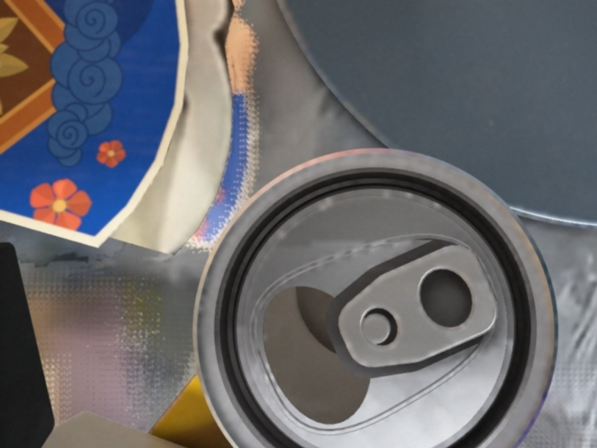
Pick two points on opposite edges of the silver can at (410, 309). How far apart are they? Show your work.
Physical size ≈ 5.1 cm
Edge pixels: (194, 309), (557, 309)
Size in pixels = 557 − 194 = 363 px
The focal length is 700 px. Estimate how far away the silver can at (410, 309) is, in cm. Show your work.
Depth = focal length × physical size / size in pixels = 700 × 5.1 / 363 = 9.8 cm
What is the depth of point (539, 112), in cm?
23.0
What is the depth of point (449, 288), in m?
0.102
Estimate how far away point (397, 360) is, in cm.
10.0
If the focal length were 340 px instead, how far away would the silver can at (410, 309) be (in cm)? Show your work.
Depth = focal length × physical size / size in pixels = 340 × 5.1 / 363 = 4.8 cm
